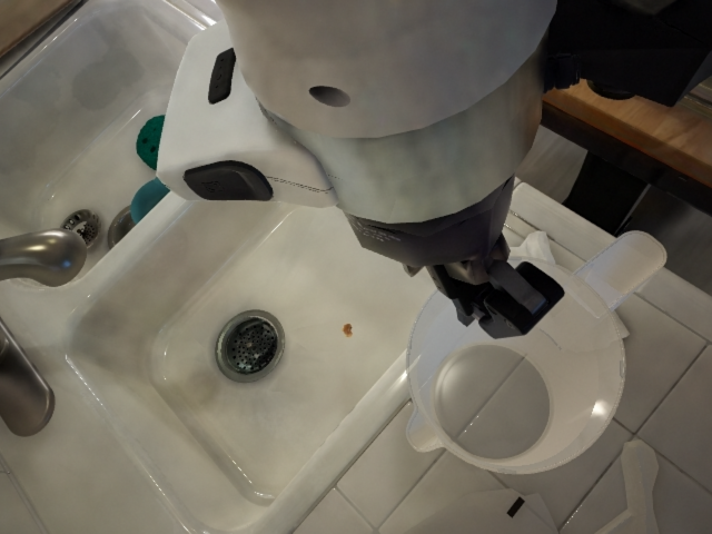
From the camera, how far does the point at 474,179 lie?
0.15 m

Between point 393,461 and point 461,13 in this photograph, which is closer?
point 461,13

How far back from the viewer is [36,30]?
0.83 m

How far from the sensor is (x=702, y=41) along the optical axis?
0.16m

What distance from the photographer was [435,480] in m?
0.49

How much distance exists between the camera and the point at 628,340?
503mm

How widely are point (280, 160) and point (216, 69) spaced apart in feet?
0.16

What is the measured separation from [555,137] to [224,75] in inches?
63.97

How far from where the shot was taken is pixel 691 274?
140.3 cm

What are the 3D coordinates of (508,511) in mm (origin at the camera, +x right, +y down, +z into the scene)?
(132, 212, 454)

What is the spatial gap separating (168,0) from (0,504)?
28.71 inches

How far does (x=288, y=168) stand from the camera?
0.498ft

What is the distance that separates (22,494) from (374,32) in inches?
25.67

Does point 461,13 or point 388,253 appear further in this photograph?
point 388,253

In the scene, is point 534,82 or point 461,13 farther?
point 534,82

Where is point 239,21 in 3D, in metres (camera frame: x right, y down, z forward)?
(-0.025, -0.053, 0.110)

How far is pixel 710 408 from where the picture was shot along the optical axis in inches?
18.57
